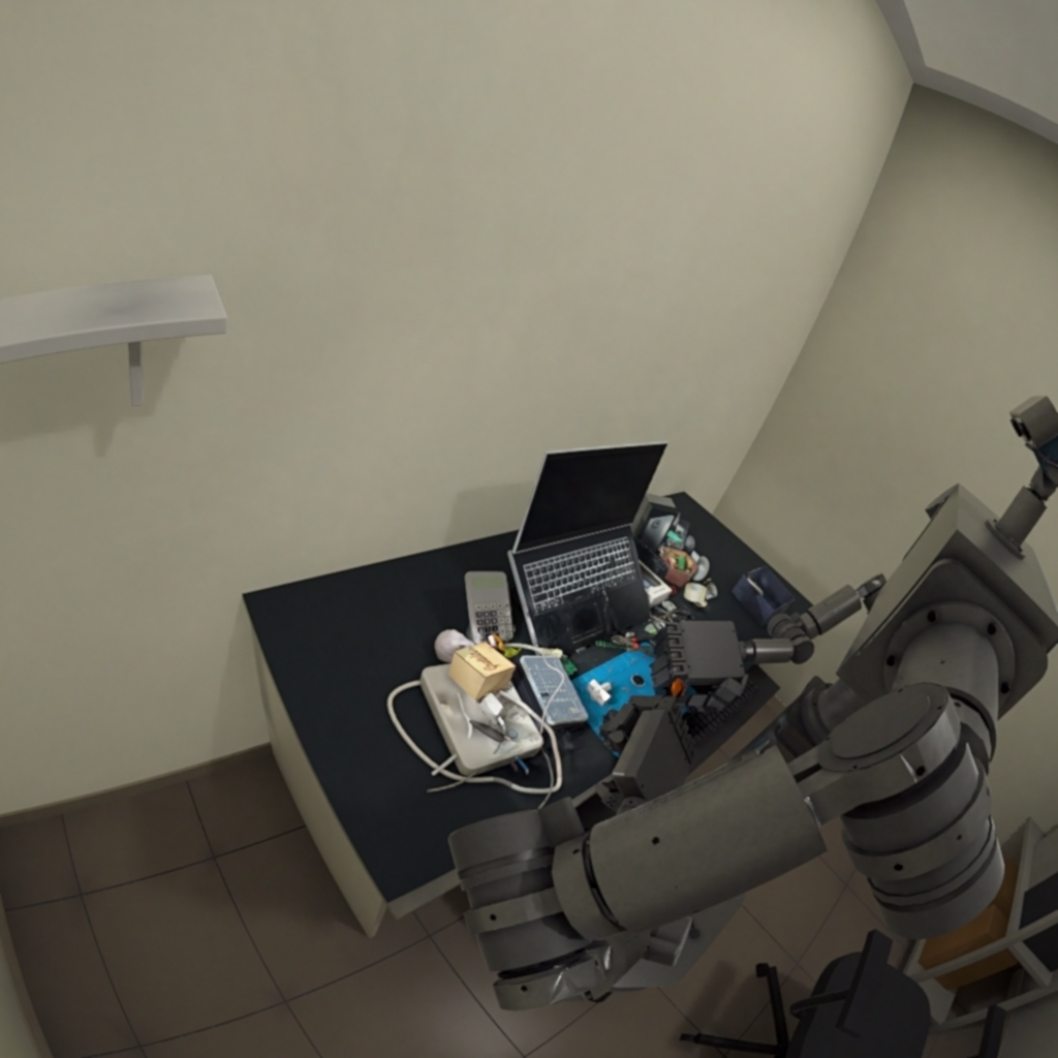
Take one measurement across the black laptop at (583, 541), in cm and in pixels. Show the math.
Real size ≈ 44.1 cm
Edges: (572, 651), (593, 447)
Size in pixels = √((593 − 572)² + (651 − 447)²) = 205 px
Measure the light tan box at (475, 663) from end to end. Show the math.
Real size ≈ 10.4 cm
Edges: (460, 648), (501, 689)
Size in pixels = √((501 − 460)² + (689 − 648)²) = 58 px
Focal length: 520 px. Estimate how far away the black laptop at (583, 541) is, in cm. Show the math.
Distance from the camera = focal length × real size ÷ size in pixels = 520 × 44.1 ÷ 205 = 111.9 cm
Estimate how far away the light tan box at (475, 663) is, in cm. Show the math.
Distance from the camera = focal length × real size ÷ size in pixels = 520 × 10.4 ÷ 58 = 93.2 cm
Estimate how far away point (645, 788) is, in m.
0.568
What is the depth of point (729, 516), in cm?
222.0
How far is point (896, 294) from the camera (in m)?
1.445
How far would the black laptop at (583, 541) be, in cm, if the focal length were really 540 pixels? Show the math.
Distance from the camera = focal length × real size ÷ size in pixels = 540 × 44.1 ÷ 205 = 116.2 cm
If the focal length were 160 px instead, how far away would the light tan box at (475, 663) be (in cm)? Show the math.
Distance from the camera = focal length × real size ÷ size in pixels = 160 × 10.4 ÷ 58 = 28.7 cm
